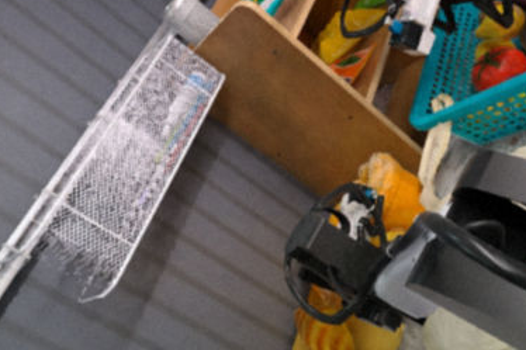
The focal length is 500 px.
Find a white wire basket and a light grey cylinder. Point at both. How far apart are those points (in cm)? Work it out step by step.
White wire basket: at (128, 255), depth ≈ 56.2 cm
Light grey cylinder: at (186, 17), depth ≈ 74.2 cm
Difference across the image ≈ 33.4 cm
Depth difference = 74.2 - 56.2 = 18.0 cm
Distance = √(difference across the image² + depth difference²) = √(33.4² + 18.0²) = 37.9 cm
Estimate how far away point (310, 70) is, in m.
0.707
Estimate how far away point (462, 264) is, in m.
0.264
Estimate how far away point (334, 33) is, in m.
0.871
